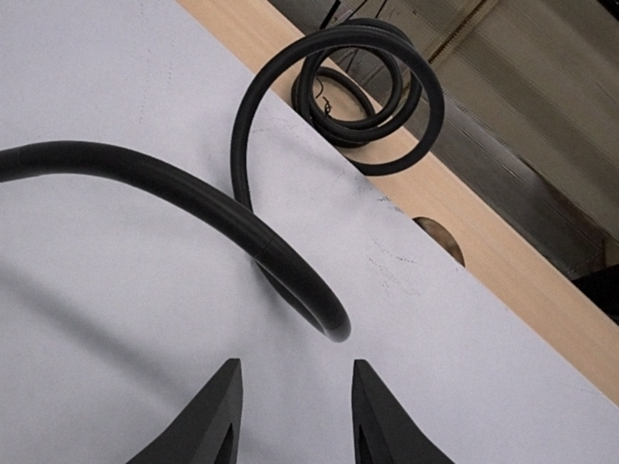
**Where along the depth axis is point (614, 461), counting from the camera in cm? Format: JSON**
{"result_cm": 23.0}

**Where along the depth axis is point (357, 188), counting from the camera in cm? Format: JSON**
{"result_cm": 23.6}

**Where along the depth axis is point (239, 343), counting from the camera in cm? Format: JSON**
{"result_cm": 16.1}

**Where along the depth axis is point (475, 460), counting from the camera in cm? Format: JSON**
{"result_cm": 18.6}

